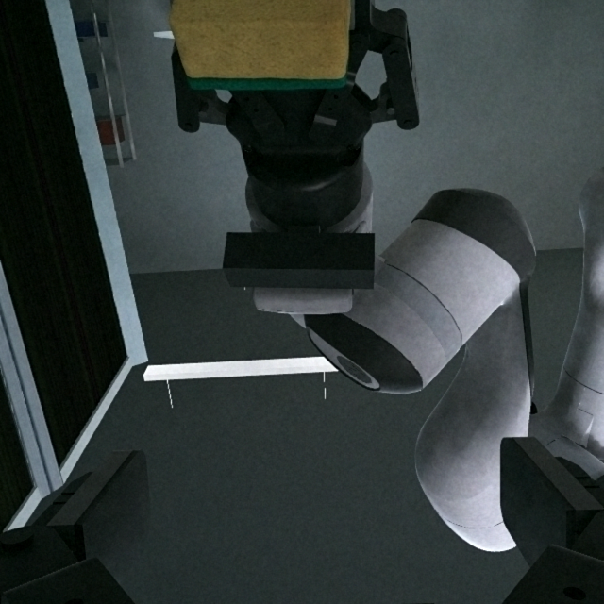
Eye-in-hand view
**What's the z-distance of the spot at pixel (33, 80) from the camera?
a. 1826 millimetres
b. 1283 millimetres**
b.

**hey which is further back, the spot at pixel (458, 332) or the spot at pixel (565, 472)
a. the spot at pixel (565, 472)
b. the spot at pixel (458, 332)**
b.

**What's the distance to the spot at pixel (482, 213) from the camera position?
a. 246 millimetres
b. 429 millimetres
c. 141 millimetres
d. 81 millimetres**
b.

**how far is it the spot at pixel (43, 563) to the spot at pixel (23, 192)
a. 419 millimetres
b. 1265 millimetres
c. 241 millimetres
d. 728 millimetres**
b.

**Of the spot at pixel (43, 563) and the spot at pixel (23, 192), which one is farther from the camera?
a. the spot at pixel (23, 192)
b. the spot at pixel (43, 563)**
a.

